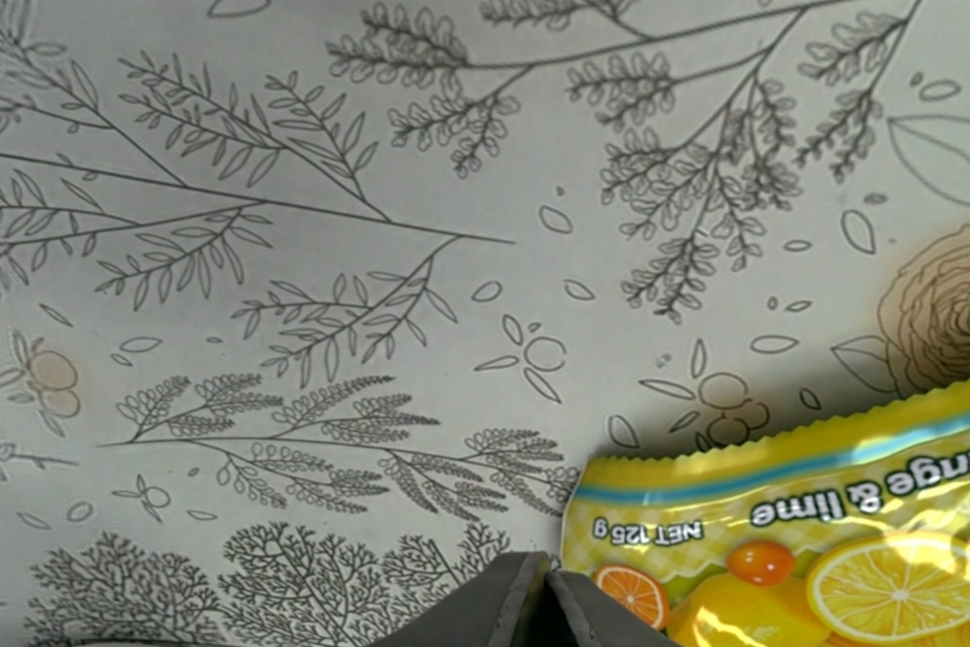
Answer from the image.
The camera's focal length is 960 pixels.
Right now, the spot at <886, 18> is 0.11 m from the gripper tips.
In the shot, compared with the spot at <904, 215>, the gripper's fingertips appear lower.
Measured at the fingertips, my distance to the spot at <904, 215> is 0.11 m.
